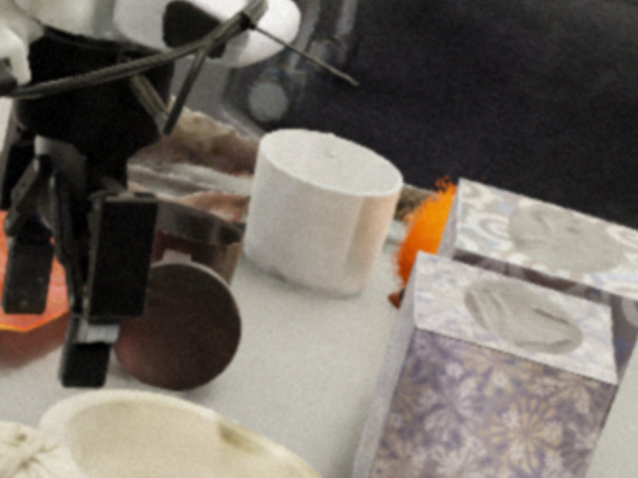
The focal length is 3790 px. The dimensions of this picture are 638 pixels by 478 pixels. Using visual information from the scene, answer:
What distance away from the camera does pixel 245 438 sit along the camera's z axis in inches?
78.09

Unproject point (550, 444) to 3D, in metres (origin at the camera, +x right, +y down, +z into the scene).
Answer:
(0.119, 0.106, 1.953)

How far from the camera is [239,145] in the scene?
2.386 meters

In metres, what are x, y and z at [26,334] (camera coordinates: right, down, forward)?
(-0.163, 0.053, 2.110)

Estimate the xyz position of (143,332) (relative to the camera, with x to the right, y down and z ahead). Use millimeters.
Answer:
(-96, 51, 2085)

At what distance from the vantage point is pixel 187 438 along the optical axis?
1986mm

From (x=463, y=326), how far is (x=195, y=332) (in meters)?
0.197

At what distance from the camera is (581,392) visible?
1.942 m

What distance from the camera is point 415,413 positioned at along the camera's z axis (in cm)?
194.7

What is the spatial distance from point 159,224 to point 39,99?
49.2 centimetres

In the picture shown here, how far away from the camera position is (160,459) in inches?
78.09

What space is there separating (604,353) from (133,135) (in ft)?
1.086

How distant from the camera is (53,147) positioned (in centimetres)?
180.8

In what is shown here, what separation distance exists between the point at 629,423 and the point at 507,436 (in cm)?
29.3

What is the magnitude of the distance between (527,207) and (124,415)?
11.46 inches

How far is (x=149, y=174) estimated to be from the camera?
2353mm

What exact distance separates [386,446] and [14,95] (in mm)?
376

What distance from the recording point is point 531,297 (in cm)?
201.6
